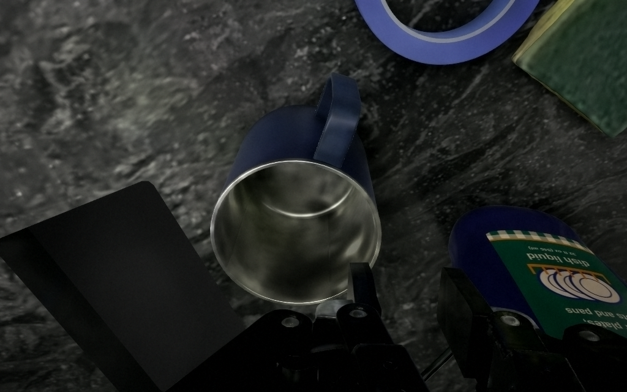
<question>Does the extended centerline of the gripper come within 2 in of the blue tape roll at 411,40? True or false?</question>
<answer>false</answer>
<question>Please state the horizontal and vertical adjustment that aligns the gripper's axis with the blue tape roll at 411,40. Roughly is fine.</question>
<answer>Move 1 in to the right and 4 in up.</answer>
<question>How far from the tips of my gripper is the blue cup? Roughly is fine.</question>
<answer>It measures 6 in.</answer>
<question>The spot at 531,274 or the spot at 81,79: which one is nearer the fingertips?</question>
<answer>The spot at 531,274 is the nearer one.</answer>
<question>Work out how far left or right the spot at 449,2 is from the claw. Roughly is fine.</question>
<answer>About 2 in to the right.</answer>
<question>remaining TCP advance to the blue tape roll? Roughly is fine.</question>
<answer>Still 4 in.</answer>
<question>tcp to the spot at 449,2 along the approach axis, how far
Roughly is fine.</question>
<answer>5 in more.</answer>
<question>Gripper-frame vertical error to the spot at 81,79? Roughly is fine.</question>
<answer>The up/down offset of the spot at 81,79 from the tool axis, in the end effector's frame, is 3 in up.</answer>
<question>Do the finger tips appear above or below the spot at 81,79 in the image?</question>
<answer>The finger tips appear below the spot at 81,79 in the image.</answer>
